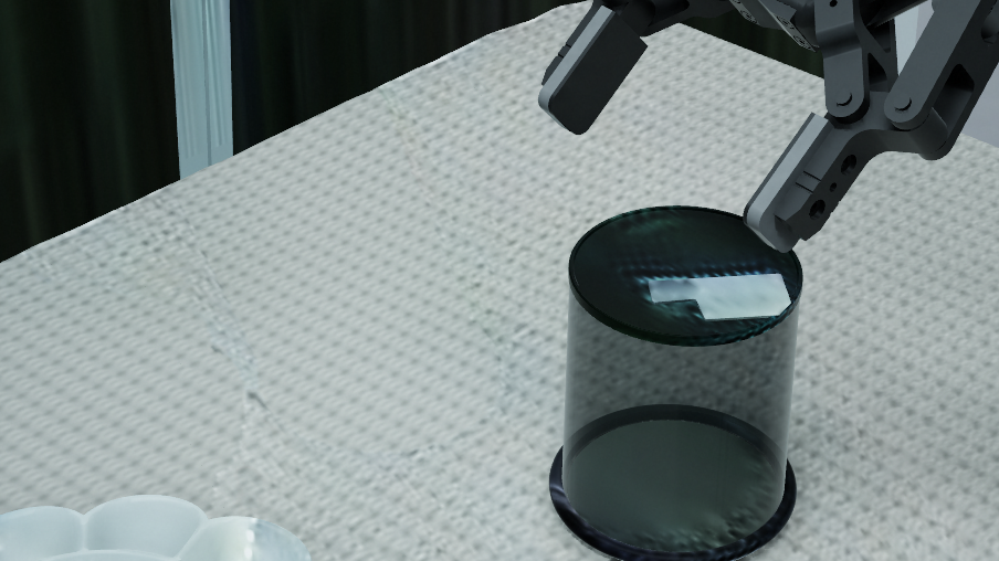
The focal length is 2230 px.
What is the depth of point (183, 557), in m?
0.761
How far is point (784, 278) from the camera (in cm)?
76.7
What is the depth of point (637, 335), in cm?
74.0
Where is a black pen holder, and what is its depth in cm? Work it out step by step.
Location: (640, 326)
Edges: (565, 380), (792, 387)
Apparent size = sqrt((792 - 565)^2 + (387 - 380)^2) = 227 px
Physical size: about 7.9 cm
Distance = focal length * physical size / apparent size = 2230 * 7.9 / 227 = 77.6 cm
